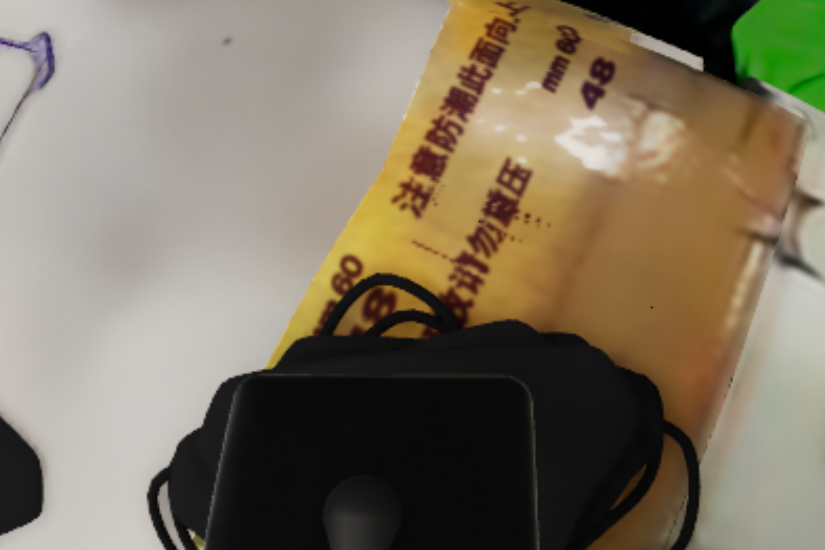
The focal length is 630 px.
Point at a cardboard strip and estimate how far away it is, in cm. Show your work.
Position in the image: (656, 238)
Endpoints: (380, 173), (758, 300)
Size in the image = sqrt((758 - 380)^2 + (300 - 173)^2) = 399 px
Actual size: about 17.7 cm
Distance = focal length * actual size / size in the image = 630 * 17.7 / 399 = 27.9 cm
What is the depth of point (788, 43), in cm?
50.7
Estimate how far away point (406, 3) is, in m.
0.288
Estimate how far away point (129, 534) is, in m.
0.251
